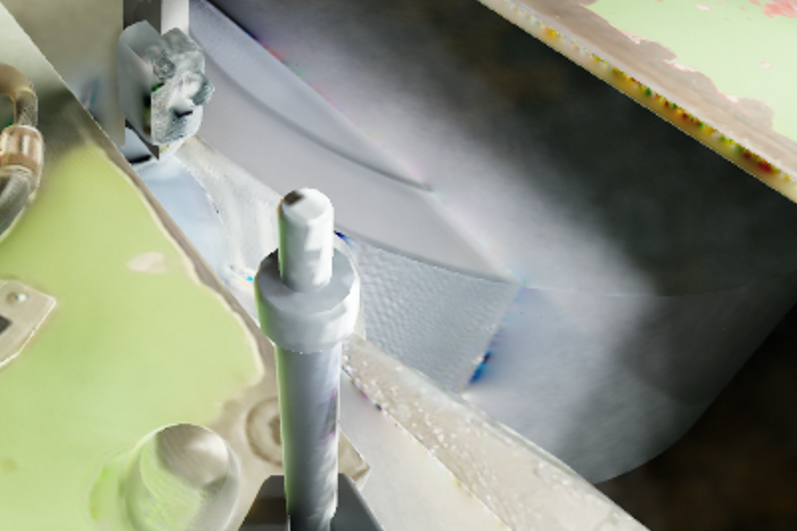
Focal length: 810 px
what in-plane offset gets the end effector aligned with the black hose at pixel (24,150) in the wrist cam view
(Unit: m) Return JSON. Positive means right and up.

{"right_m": -0.067, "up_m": 0.016}

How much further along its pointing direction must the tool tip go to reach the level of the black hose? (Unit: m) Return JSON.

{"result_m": 0.103}

